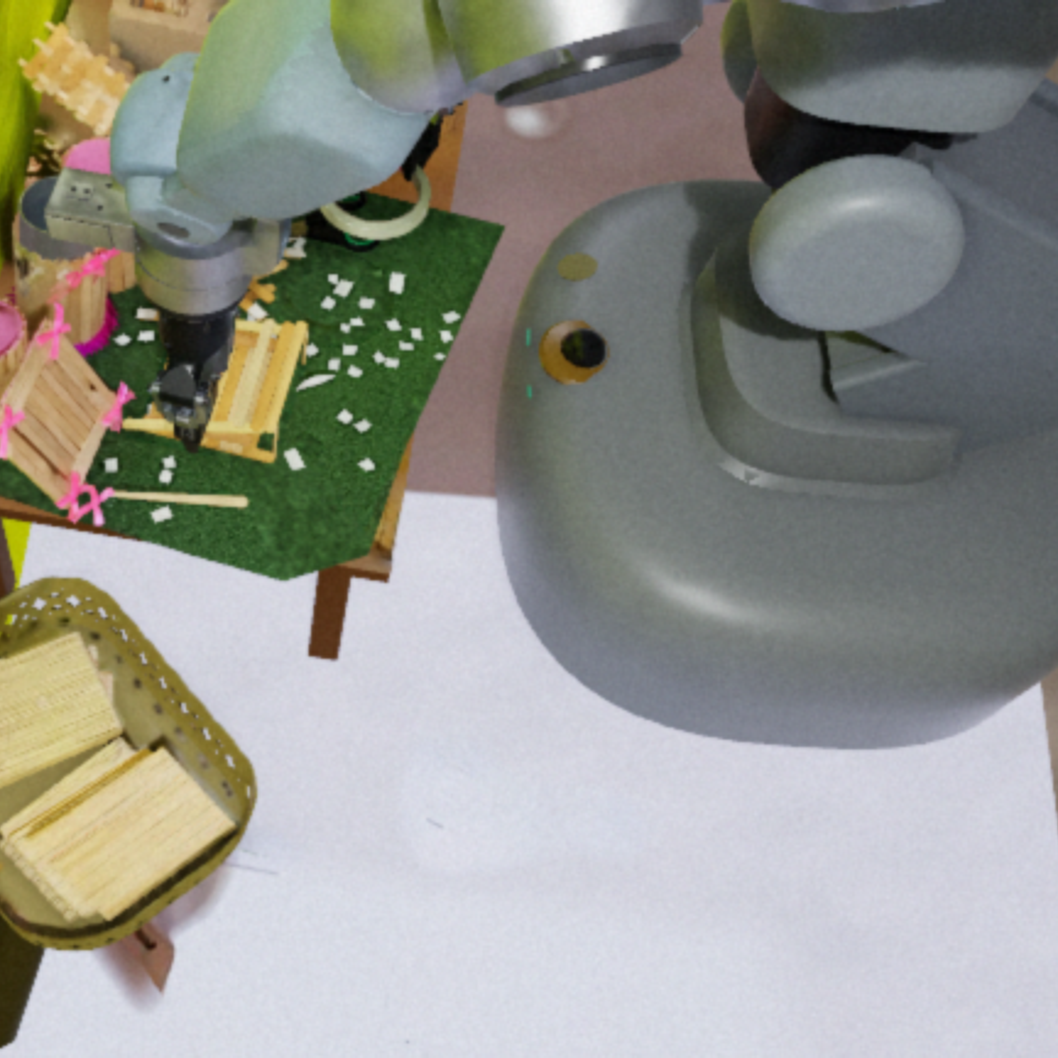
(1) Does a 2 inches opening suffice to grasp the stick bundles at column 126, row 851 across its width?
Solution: nope
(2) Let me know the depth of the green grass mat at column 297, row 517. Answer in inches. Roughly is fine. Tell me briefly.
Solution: The camera is 44 inches from the green grass mat at column 297, row 517.
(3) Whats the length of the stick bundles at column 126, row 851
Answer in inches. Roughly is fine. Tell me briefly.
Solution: Maybe 5 inches.
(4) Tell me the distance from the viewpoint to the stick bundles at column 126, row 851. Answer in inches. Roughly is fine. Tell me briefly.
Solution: Approximately 41 inches.
